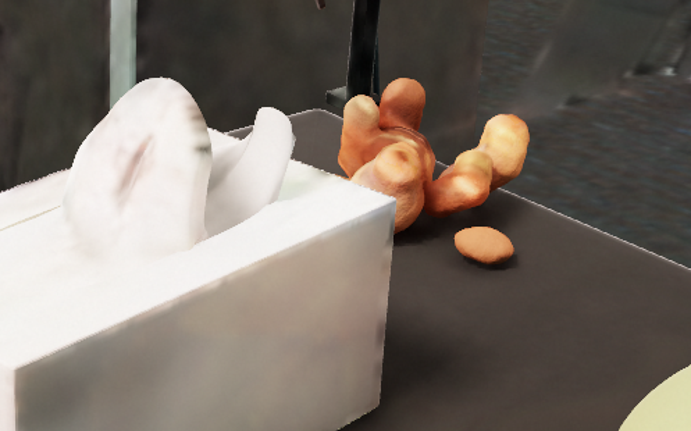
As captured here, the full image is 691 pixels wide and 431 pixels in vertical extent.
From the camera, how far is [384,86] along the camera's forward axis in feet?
6.906

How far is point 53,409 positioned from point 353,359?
170 millimetres

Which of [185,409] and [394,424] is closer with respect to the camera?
[185,409]

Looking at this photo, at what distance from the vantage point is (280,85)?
1.975 meters

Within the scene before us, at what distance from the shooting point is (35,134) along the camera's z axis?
1.986 metres

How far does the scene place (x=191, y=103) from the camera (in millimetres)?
631

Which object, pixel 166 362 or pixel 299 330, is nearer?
pixel 166 362

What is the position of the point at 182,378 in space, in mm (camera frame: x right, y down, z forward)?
(-59, 60, 611)

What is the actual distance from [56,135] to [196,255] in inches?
53.58

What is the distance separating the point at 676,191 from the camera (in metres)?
2.413

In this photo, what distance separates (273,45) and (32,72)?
285 mm

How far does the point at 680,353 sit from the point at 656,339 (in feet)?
0.050

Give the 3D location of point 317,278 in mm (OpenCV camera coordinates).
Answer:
(-11, 25, 658)

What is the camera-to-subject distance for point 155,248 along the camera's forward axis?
62.7 centimetres

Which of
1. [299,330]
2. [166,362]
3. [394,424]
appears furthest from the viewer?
[394,424]

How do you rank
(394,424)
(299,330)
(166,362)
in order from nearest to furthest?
(166,362), (299,330), (394,424)

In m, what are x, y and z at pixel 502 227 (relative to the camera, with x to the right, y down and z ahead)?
(0.083, 0.006, 0.903)

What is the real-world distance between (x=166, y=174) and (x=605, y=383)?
0.794 ft

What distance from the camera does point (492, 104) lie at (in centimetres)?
269.1

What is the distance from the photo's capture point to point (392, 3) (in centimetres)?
206.2

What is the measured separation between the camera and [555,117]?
265.5cm

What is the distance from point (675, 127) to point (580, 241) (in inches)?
70.91
